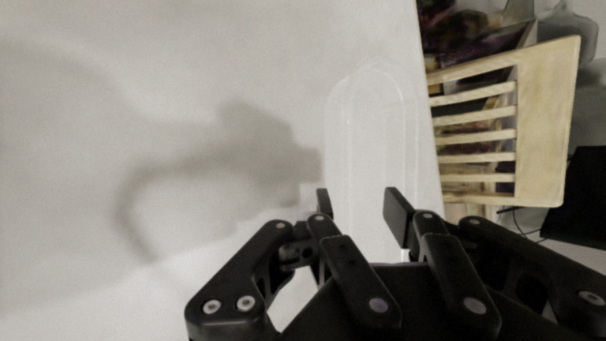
| the spot at column 417, row 75 lateral displacement from the jaws | Right 10.4 centimetres |
| fingertips to the spot at column 308, row 151 | 4.7 centimetres |
| gripper tip distance to the spot at column 347, row 55 | 12.0 centimetres |
| the spot at column 417, row 75 forward offset from the jaw tips along the gripper's pointing direction | 17.9 centimetres |
